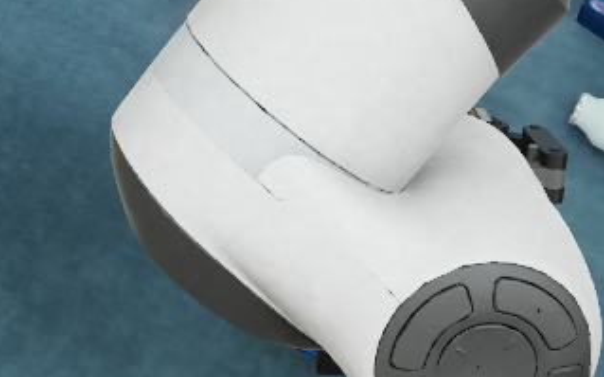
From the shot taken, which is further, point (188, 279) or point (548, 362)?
point (188, 279)

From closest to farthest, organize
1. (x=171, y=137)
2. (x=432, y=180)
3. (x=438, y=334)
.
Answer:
(x=438, y=334)
(x=171, y=137)
(x=432, y=180)

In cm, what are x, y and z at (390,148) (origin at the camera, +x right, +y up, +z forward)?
(2.9, 1.3, 47.4)

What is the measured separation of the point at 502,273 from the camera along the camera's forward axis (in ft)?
1.457

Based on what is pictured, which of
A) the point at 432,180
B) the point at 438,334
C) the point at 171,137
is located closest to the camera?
the point at 438,334

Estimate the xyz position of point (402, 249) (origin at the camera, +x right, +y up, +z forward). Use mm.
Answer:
(31, -19, 451)

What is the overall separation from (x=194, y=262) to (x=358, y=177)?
0.062 m

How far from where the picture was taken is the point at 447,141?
1.832 feet

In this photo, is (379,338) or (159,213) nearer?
(379,338)

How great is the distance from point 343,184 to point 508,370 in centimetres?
7.7

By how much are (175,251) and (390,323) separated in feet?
0.269

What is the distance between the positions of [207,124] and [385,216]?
0.065 meters

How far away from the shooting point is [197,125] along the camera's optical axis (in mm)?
469

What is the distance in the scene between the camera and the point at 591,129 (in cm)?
102.4

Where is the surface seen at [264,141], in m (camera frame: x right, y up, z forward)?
(-0.012, 0.015, 0.464)

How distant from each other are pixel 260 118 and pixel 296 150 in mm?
16

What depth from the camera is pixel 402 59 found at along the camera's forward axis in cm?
45.8

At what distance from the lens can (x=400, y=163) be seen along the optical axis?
0.483m

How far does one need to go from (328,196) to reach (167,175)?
0.054 metres

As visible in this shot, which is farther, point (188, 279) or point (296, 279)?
point (188, 279)

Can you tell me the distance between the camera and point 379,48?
45.6 centimetres

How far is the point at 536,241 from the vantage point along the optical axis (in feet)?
1.512

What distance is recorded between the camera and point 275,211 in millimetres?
463
